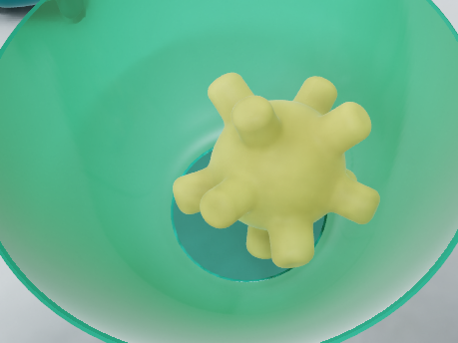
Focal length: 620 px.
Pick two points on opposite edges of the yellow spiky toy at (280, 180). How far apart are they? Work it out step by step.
Physical size: about 7.3 cm
Edges: (253, 256), (319, 76)
Size in pixels = sqrt((319 - 253)^2 + (256 - 76)^2) = 192 px
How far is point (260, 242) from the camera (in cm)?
23.4
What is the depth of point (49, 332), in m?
0.23
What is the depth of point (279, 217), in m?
0.21
